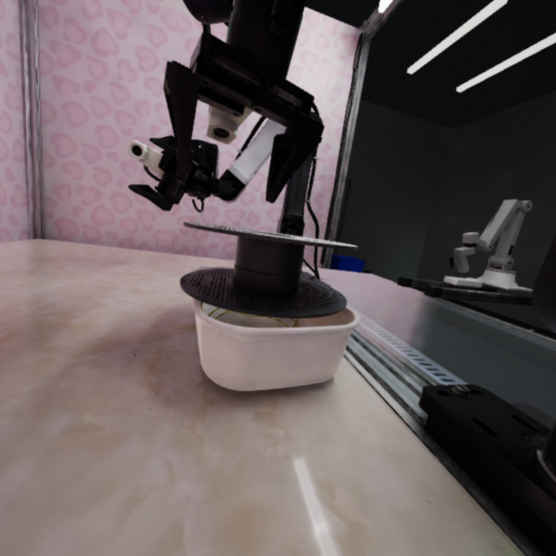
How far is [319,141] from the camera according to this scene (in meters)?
0.24

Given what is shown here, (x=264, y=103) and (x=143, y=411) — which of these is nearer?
(x=143, y=411)

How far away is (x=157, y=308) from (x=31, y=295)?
0.17m

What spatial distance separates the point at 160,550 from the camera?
10.7cm

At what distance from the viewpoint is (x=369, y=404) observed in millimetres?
220

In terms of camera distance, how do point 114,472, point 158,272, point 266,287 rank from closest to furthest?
point 114,472 → point 266,287 → point 158,272

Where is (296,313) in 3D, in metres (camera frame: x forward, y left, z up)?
(0.216, -0.016, -0.031)

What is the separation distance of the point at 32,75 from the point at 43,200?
0.35m

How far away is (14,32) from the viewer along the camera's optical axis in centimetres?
64.2

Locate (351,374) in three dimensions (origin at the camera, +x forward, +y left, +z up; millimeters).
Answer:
(266, -80, -104)

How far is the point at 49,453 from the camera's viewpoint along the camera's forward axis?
5.47 inches

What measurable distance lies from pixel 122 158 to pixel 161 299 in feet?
2.26

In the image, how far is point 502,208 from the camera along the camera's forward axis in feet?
2.74

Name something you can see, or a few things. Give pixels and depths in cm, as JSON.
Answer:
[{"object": "dark grey spool", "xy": [278, 288], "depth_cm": 26.4}]

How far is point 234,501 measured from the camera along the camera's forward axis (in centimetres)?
13.0

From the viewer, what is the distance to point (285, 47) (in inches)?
7.76

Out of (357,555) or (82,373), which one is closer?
(357,555)

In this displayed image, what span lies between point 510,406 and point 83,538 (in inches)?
11.41
